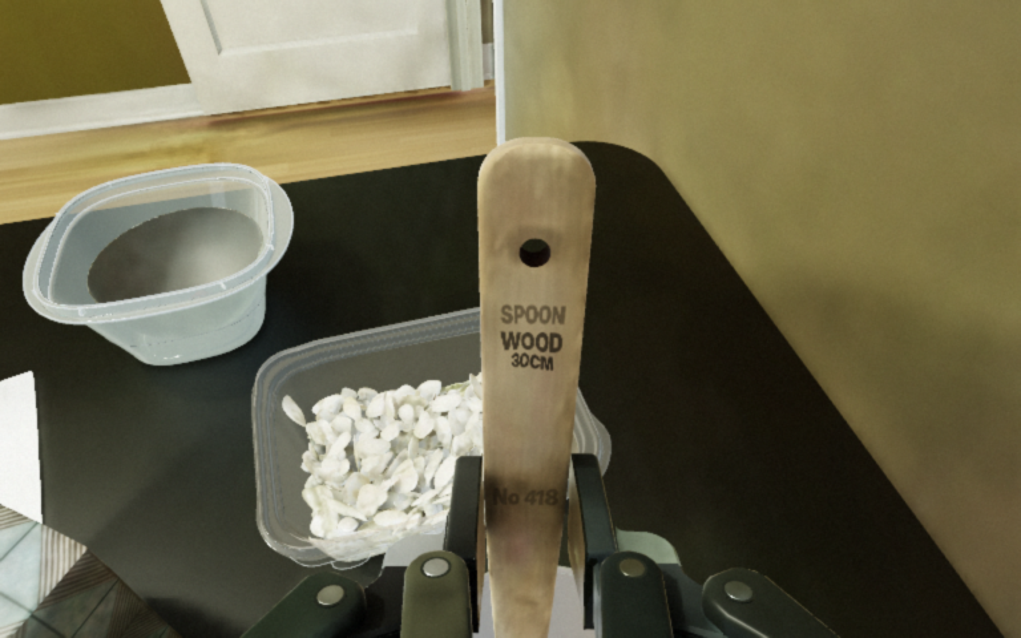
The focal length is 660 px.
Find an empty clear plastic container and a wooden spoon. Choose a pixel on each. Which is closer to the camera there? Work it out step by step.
Empty clear plastic container: at (140, 198), depth ≈ 51.5 cm
Wooden spoon: at (519, 475), depth ≈ 16.0 cm
Depths: 16.0 < 51.5
Answer: wooden spoon
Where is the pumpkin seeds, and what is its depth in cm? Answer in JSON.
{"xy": [426, 455], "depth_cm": 41.2}
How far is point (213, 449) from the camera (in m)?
0.438
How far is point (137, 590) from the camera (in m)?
0.373
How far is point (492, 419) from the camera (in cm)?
15.0
